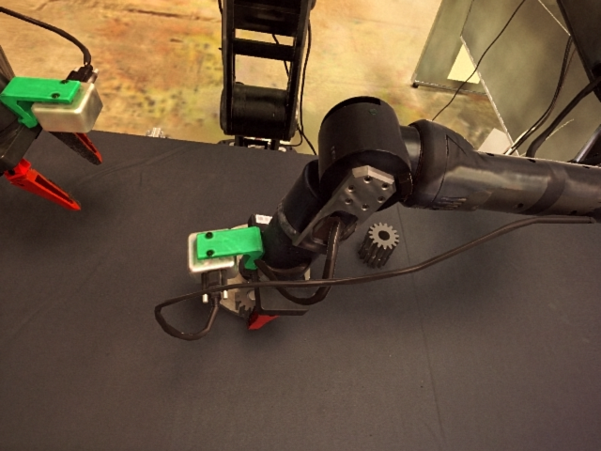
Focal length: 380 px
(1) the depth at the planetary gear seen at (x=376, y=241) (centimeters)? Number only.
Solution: 48.4
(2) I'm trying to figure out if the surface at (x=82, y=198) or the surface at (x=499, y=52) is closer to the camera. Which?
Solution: surface at (x=82, y=198)
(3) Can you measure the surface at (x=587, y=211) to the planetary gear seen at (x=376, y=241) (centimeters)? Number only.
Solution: 24.0
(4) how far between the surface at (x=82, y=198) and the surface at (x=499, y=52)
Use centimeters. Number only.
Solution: 187.4
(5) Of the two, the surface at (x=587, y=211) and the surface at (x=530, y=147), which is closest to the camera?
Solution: surface at (x=587, y=211)
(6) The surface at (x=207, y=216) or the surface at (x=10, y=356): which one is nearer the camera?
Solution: surface at (x=10, y=356)
